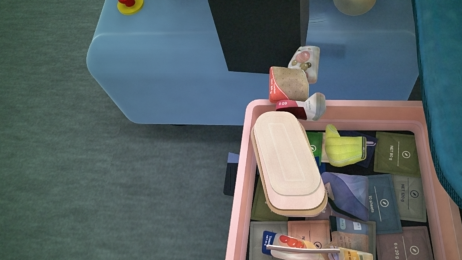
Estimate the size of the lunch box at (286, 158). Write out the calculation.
Real size ≈ 15.1 cm
Endpoints: (275, 111), (301, 216)
Size in the image = √((301 − 275)² + (216 − 111)²) = 108 px
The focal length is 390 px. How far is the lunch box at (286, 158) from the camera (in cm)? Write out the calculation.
Depth = focal length × real size ÷ size in the image = 390 × 15.1 ÷ 108 = 54.5 cm
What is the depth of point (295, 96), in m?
0.564
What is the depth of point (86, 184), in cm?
108.8
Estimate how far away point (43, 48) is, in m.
1.328
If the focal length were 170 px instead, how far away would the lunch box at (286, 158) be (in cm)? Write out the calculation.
Depth = focal length × real size ÷ size in the image = 170 × 15.1 ÷ 108 = 23.8 cm
